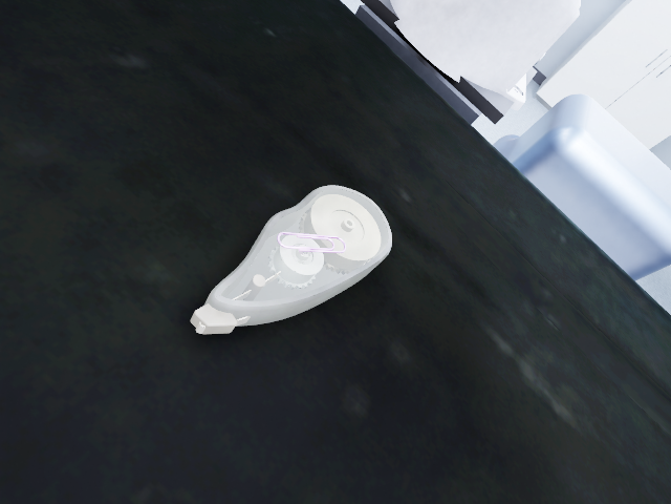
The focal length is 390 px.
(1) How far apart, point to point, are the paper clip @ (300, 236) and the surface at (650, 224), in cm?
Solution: ~45.7 cm
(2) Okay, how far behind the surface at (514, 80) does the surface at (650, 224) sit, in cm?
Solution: ~7.6 cm
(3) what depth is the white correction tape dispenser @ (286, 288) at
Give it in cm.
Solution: ~12.5 cm
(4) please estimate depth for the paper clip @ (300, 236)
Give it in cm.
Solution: ~13.8 cm
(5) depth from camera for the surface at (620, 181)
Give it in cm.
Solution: ~42.4 cm
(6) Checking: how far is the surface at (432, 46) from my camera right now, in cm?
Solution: ~32.5 cm
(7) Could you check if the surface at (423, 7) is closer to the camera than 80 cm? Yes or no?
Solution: yes
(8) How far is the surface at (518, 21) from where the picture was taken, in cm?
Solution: ~30.8 cm
